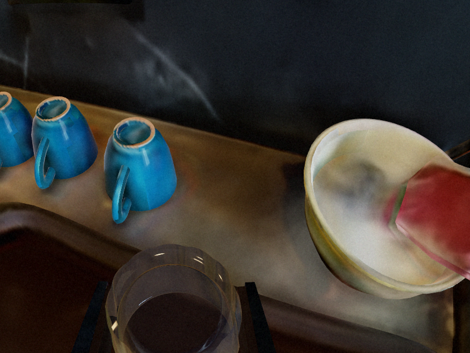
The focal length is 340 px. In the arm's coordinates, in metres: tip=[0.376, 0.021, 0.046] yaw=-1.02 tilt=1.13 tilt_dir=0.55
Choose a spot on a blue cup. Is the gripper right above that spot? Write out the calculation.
Blue cup: at (130, 152)
Going straight down, the gripper lands at: (180, 345)
Gap right in the picture ≈ -0.037 m
Gap up in the picture ≈ 0.126 m
Picture right, in the arm's axes = (cos(yaw), sin(yaw)) = (cos(-1.02), sin(-1.02)) = (0.523, -0.852)
Picture up, in the arm's axes = (-sin(yaw), cos(yaw)) = (0.852, 0.523)
Move = gap right * picture right + gap up * picture up = -0.037 * (0.523, -0.852) + 0.126 * (0.852, 0.523) = (0.088, 0.097) m
Goal = tip + move = (0.376, 0.021) + (0.088, 0.097) = (0.464, 0.118) m
Distance to move = sqrt(0.088^2 + 0.097^2) = 0.131 m
Lined up (within 0.02 m)? 0.131 >= 0.02, so no
